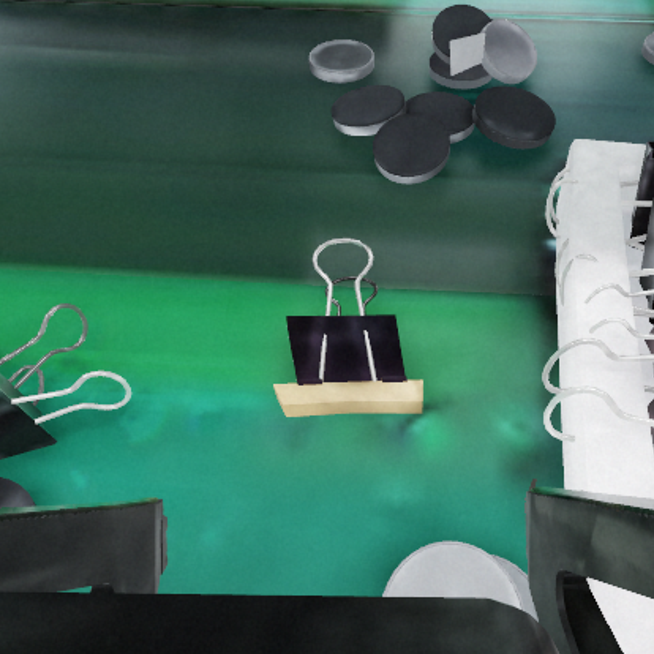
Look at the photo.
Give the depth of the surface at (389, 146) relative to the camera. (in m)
Approximately 0.278 m.
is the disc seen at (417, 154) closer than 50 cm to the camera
yes
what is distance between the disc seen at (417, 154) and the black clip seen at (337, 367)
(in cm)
Roughly 12.7 cm.
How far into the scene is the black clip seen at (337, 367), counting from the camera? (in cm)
Depth: 20.5 cm.
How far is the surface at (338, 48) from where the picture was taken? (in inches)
The surface at (338, 48) sits about 13.6 in away.
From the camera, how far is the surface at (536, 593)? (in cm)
It's 9.0 cm away.
